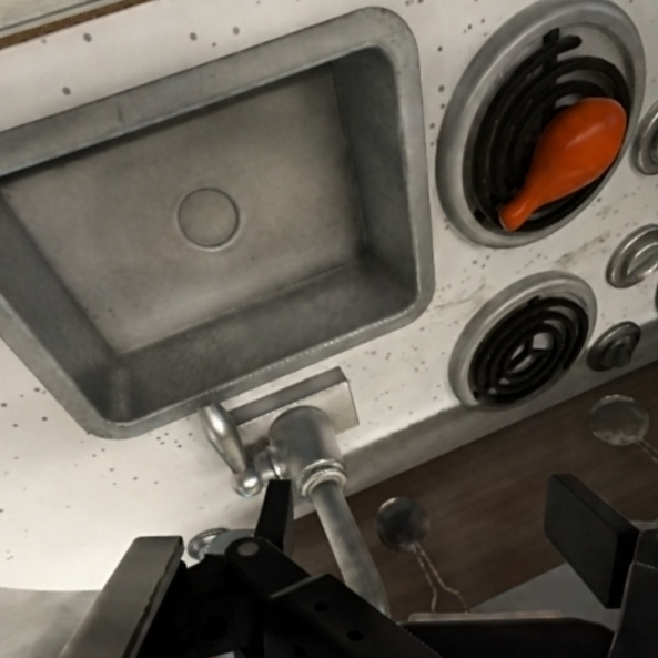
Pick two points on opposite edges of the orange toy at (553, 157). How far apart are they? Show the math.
Real size ≈ 3.6 cm
Edges: (538, 142), (582, 186)
Size in the image = √((582 − 538)² + (186 − 142)²) = 62 px
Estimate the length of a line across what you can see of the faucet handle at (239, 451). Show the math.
Real size ≈ 7.1 cm
Edges: (213, 398), (259, 491)
Size in the image = √((259 − 213)² + (491 − 398)²) = 104 px
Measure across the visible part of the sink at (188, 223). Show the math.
Real size ≈ 18.2 cm
Edges: (141, 84), (246, 391)
Size in the image = √((246 − 141)² + (391 − 84)²) = 324 px
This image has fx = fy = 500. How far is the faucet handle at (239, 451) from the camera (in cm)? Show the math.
Distance from the camera = focal length × real size ÷ size in the image = 500 × 7.1 ÷ 104 = 34.1 cm
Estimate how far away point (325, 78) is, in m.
0.298
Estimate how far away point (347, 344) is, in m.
0.350
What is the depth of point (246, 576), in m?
0.099
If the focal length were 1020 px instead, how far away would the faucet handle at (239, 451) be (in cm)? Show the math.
Distance from the camera = focal length × real size ÷ size in the image = 1020 × 7.1 ÷ 104 = 69.6 cm
